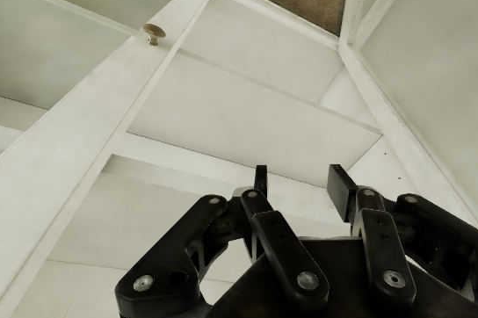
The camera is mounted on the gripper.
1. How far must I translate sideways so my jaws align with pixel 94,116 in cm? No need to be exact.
left: 18 centimeters
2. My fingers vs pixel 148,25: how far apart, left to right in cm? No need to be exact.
left: 18 centimeters
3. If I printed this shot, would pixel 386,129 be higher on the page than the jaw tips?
yes
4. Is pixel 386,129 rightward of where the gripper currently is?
yes
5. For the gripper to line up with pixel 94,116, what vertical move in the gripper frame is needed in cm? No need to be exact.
up: 3 centimeters
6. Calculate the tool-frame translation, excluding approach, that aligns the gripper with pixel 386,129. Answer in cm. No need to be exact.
right: 25 centimeters, down: 7 centimeters
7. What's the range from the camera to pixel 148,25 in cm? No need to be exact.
around 34 centimeters
